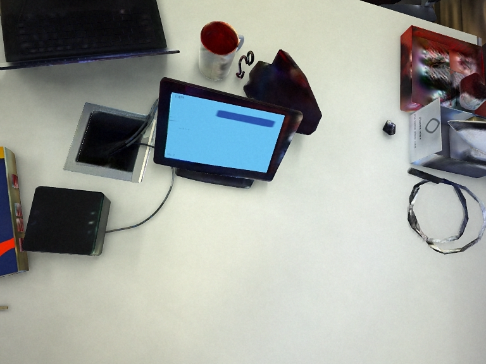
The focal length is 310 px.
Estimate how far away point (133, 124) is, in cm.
70.6
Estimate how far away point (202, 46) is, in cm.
67.8
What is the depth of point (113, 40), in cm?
72.9
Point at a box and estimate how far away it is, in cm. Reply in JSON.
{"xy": [434, 138], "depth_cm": 76.2}
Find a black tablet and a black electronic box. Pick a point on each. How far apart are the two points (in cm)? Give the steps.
Black tablet: pixel (257, 137), depth ≈ 61.7 cm
Black electronic box: pixel (76, 220), depth ≈ 57.1 cm
Gap across the image ≈ 37.1 cm
Depth gap = 61.7 − 57.1 = 4.6 cm
Distance = √(gap across the image² + depth gap²) = √(37.1² + 4.6²) = 37.4 cm
